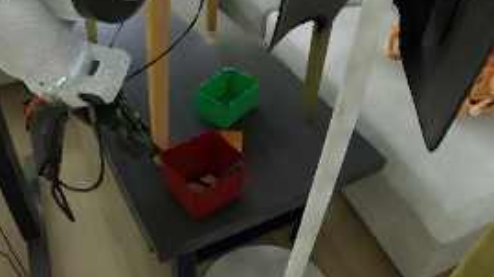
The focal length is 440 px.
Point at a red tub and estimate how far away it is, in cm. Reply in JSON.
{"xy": [184, 155], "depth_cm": 86.4}
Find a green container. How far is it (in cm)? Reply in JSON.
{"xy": [232, 92], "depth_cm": 114.1}
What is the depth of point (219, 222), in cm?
83.3
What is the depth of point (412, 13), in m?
0.857
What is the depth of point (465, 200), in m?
0.936
